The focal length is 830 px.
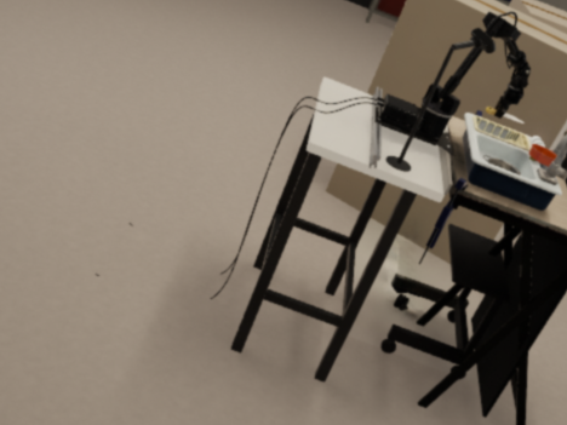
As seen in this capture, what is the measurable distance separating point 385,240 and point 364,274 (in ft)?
0.431

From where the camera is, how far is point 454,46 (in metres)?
2.134

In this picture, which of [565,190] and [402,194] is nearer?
[402,194]

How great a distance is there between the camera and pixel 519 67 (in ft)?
8.448

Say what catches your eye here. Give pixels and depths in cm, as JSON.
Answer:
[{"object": "toy sink", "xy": [530, 194], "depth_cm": 232.1}]

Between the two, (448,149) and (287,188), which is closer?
(448,149)

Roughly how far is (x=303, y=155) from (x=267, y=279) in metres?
0.536

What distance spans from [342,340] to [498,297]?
1.807 ft

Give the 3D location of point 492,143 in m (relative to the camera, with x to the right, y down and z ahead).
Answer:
(0.625, -0.207, 2.482)

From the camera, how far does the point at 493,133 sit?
8.582 ft

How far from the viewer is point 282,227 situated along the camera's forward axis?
2.357 metres

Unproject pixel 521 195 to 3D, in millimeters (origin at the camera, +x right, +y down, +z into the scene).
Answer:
(667, -47, 2319)

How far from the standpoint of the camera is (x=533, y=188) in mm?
2310

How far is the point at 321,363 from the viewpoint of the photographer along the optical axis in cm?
256.6

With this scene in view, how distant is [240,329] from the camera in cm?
253.9

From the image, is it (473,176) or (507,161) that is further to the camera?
(507,161)

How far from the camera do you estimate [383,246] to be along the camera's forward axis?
92.48 inches

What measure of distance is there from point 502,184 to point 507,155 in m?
0.211
